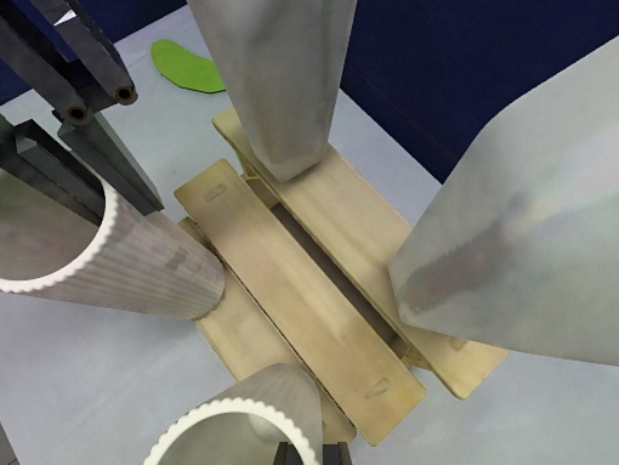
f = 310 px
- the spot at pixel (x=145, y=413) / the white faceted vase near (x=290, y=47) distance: 41.1 centimeters
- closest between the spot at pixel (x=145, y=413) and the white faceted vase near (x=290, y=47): the white faceted vase near (x=290, y=47)
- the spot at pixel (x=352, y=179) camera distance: 26.6 centimeters
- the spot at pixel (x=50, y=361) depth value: 38.4 centimeters
